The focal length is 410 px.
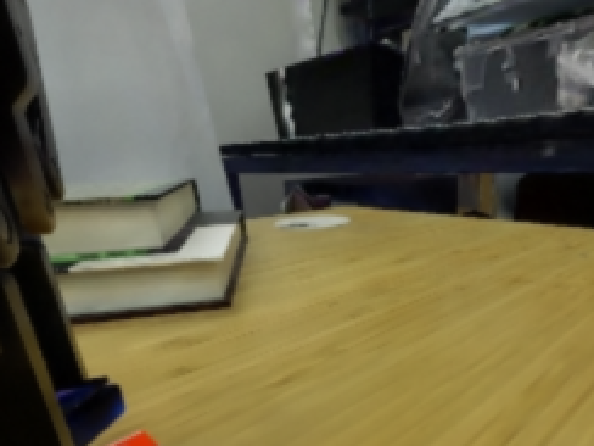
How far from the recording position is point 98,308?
0.236 metres

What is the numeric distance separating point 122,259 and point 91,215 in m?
0.027

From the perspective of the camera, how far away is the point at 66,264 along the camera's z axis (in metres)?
0.237

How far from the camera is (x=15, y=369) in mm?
72

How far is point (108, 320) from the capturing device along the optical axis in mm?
232

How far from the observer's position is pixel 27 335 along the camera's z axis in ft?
0.247

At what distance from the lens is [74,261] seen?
0.793ft

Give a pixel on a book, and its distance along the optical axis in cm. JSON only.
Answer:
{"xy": [103, 281], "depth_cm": 23.5}

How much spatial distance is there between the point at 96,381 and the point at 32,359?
2.4 cm

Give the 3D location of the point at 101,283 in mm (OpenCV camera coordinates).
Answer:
(-95, 39, 235)

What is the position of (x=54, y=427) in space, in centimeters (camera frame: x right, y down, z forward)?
(-4.0, 3.7, 7.4)

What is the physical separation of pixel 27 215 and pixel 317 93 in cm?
106.8

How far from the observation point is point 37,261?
0.095 meters

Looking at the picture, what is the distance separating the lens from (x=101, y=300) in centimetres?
23.6
